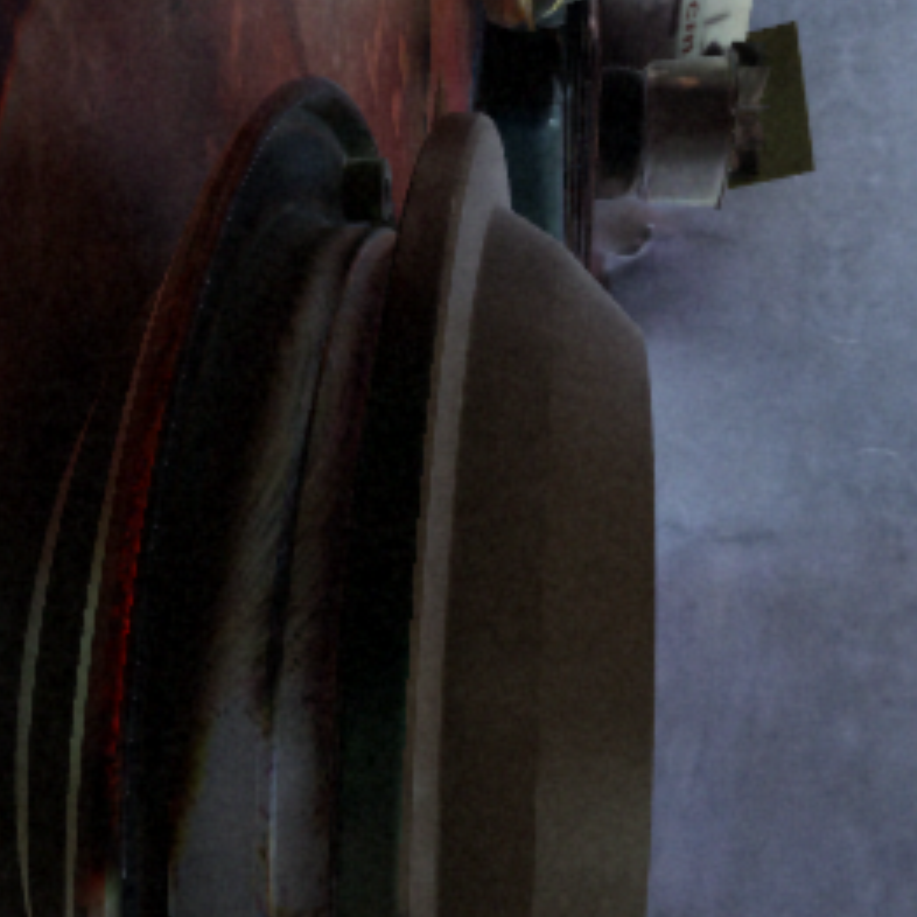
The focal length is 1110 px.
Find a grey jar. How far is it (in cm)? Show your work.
Pixel: (666, 127)
Opposite edges: (678, 202), (686, 59)
Span in pixels = √((686 − 678)² + (202 − 59)²) = 143 px
Physical span ≈ 9.3 cm
Depth = focal length × physical span / span in pixels = 1110 × 9.3 / 143 = 72.2 cm
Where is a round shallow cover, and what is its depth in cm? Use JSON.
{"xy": [526, 446], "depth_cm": 12.6}
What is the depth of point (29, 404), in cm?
14.1
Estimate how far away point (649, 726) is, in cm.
13.0
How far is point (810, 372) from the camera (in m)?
0.852
